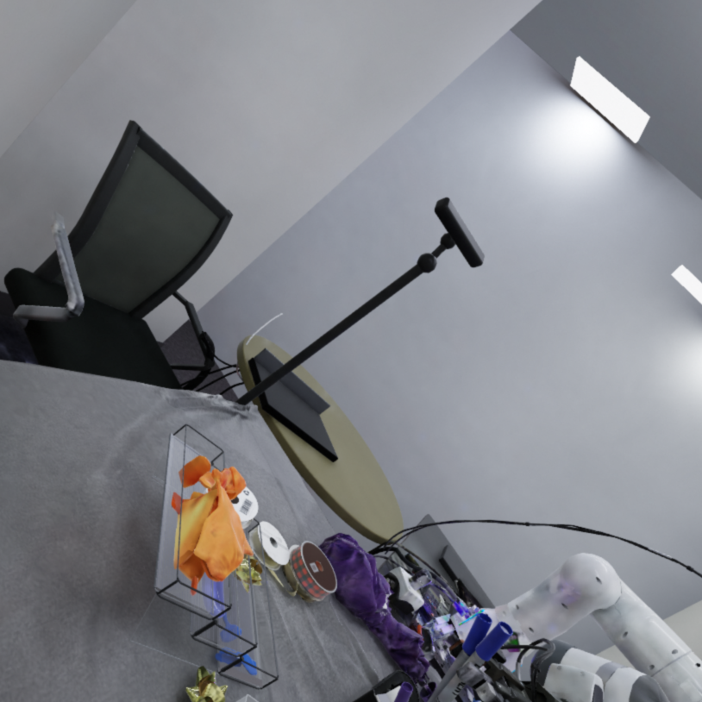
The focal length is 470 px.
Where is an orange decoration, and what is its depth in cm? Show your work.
Pixel: (218, 535)
Edge pixels: (214, 581), (220, 471)
Apparent span = sqrt((220 - 214)^2 + (581 - 471)^2) = 110 px
Physical span ≈ 11.7 cm
Depth = focal length * physical span / apparent span = 470 * 11.7 / 110 = 50.0 cm
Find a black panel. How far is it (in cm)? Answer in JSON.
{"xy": [301, 406], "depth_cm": 156.3}
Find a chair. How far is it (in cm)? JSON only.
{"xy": [134, 256], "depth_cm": 142.8}
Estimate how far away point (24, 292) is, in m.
1.203
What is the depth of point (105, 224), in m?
1.278
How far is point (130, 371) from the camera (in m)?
1.358
